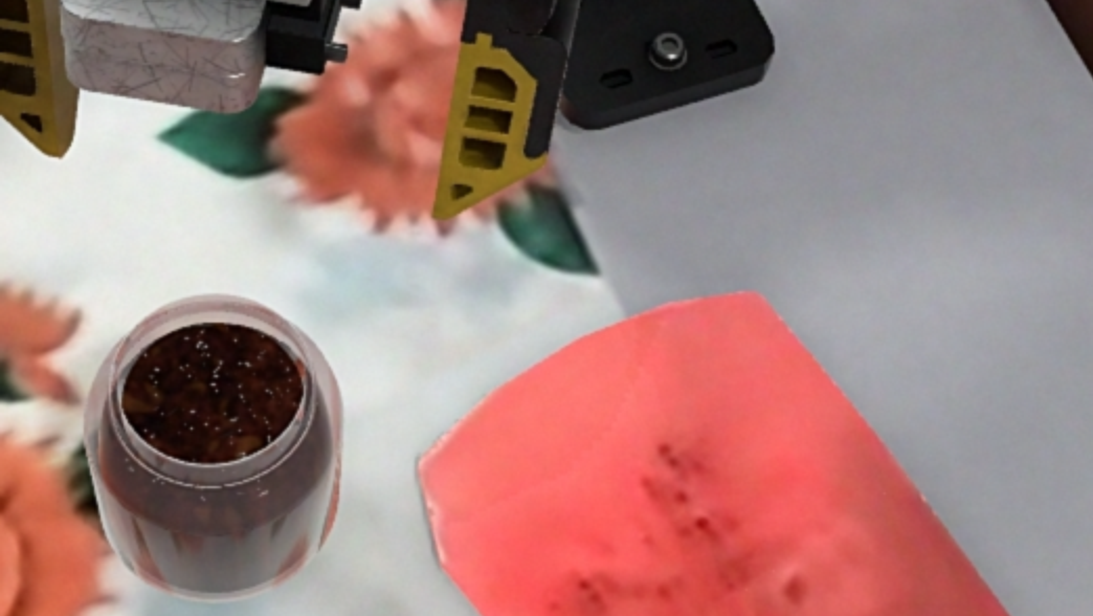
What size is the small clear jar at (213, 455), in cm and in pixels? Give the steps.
Actual size ≈ 8.5 cm
Edge pixels: (213, 293), (213, 603)
Size in pixels = 603 − 293 = 310 px
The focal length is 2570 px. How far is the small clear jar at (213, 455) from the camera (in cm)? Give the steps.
Distance from the camera = focal length × actual size / size in pixels = 2570 × 8.5 / 310 = 70.5 cm
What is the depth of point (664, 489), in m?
0.722
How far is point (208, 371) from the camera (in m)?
0.673
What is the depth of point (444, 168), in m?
0.631
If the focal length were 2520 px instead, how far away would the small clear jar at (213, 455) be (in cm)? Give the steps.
Distance from the camera = focal length × actual size / size in pixels = 2520 × 8.5 / 310 = 69.1 cm
